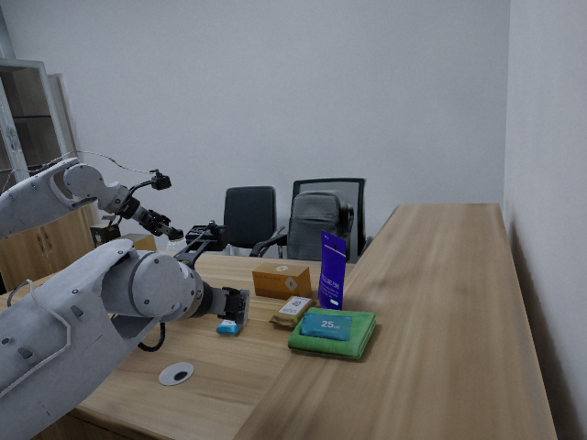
> What's the camera's distance to the teal sachet at (x=313, y=321)?
837 millimetres
> Check if the orange small box at (x=274, y=287) is closer to camera than the light grey disc at (x=167, y=377).
no
> Can you tell me which is farther away, the gold-brown flat packet at (x=290, y=308) or the point at (x=148, y=320)?
the gold-brown flat packet at (x=290, y=308)
> Give me the range from the camera to the point at (x=14, y=401).
285 millimetres
> Quick check: how far is the teal sachet at (x=313, y=321) from the orange small box at (x=274, y=287)?
217 millimetres
